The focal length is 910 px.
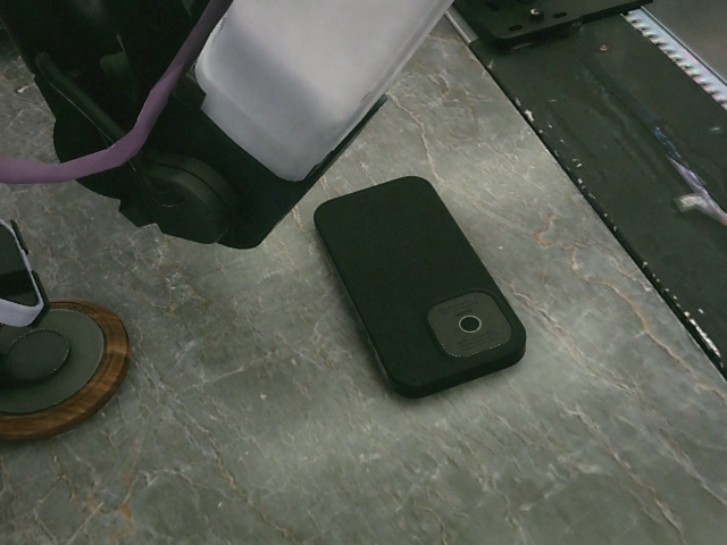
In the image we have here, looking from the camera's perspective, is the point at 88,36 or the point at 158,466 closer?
the point at 88,36

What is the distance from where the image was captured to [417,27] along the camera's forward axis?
26.1 cm

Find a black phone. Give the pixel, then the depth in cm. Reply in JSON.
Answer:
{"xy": [390, 270], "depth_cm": 50.3}

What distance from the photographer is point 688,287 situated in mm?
489

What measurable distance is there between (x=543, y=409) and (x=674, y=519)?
0.08 m

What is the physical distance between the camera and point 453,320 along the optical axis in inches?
18.65

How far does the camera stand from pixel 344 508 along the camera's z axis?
1.378ft

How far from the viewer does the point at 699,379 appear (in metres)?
0.45

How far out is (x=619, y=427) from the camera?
435 millimetres

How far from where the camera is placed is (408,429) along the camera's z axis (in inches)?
17.56

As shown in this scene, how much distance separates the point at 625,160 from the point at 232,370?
0.902 ft

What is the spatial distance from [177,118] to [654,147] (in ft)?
1.16

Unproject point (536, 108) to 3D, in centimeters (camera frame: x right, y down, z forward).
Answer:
(11.6, -11.0, 60.9)

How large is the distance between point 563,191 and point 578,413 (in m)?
0.16

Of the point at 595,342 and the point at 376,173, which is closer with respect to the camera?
the point at 595,342

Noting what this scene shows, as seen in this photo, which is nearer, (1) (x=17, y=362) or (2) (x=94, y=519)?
(2) (x=94, y=519)

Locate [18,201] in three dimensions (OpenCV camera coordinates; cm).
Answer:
(-22.7, -4.7, 59.7)

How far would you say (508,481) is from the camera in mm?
421
